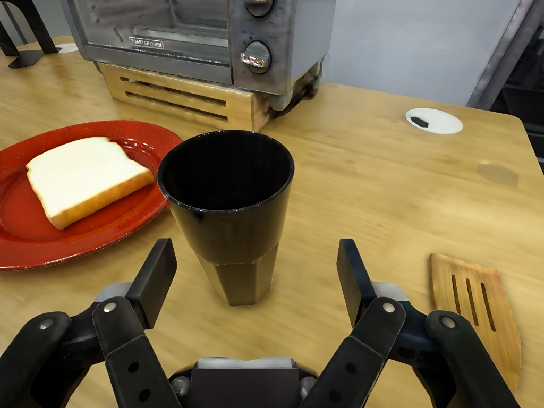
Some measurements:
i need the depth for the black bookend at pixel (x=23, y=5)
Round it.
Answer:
62 cm
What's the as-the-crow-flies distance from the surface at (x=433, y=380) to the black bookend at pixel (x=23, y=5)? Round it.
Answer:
98 cm
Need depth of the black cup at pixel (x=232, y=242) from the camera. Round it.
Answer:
14 cm
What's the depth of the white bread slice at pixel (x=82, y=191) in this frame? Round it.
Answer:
29 cm
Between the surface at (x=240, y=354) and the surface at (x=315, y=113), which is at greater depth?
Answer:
The surface at (x=315, y=113)
